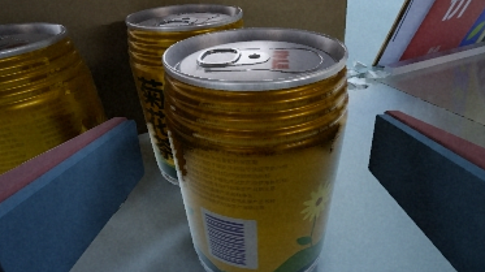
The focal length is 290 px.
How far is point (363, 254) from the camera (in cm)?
13.8
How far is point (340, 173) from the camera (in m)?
0.186
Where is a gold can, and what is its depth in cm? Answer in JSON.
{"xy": [262, 142], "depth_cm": 7.8}
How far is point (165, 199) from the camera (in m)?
0.173
